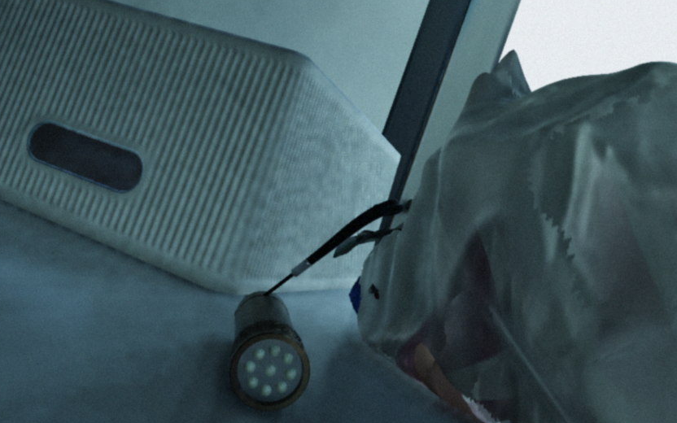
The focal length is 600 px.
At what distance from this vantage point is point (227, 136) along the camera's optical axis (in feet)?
1.303

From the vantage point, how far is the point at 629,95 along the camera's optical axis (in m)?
0.188

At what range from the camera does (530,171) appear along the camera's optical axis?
0.203m

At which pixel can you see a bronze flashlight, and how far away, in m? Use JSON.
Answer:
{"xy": [255, 352], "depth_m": 0.206}

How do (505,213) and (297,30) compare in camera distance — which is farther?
(297,30)

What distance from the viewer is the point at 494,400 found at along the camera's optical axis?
26.5cm

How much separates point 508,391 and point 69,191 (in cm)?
32.0

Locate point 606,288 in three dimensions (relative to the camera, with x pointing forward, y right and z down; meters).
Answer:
(0.196, 0.087, 0.025)

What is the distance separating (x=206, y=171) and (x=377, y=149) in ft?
0.814

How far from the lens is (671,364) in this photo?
0.184m

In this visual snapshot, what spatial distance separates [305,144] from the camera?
17.02 inches

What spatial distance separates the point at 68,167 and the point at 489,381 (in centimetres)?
49.0

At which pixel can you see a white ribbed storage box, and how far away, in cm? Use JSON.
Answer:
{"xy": [145, 133], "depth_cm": 41.3}

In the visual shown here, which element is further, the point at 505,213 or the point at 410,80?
the point at 410,80

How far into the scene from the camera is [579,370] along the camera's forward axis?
0.192 meters

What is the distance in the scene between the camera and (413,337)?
30.4cm

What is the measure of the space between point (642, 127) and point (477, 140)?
0.057 metres

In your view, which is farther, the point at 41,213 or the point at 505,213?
the point at 41,213

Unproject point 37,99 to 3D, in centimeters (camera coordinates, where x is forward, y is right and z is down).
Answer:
(44.0, -21.8, -8.1)
